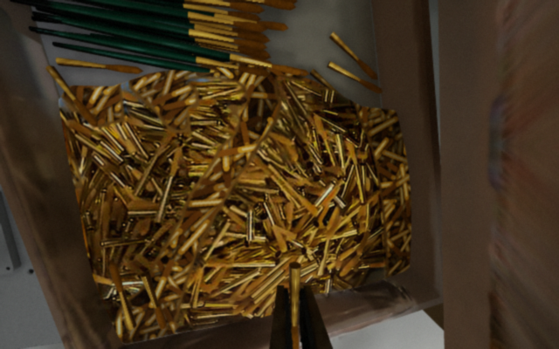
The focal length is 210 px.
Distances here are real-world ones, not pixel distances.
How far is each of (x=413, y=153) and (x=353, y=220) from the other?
8.7 cm

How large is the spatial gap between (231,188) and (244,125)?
0.057 m

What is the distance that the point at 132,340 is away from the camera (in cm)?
20.6

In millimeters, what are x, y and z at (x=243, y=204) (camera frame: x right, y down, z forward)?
(-31, 26, 183)

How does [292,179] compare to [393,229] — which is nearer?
[292,179]

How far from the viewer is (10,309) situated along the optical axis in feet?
1.458

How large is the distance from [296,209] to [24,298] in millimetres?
643

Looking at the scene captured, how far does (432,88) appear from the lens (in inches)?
7.14

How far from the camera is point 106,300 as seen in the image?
0.193 metres

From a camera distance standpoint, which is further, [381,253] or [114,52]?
[381,253]

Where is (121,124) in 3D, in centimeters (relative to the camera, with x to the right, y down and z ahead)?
(-13.5, -4.3, 18.4)

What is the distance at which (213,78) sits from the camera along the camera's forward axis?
197mm

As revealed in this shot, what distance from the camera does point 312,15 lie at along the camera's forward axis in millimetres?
212

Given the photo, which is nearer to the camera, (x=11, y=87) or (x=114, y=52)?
(x=11, y=87)

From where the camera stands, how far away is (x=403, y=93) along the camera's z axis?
0.202m

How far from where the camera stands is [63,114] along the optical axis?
187mm

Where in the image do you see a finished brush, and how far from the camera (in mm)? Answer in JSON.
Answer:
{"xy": [202, 36], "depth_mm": 182}

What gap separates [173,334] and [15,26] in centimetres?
29.4
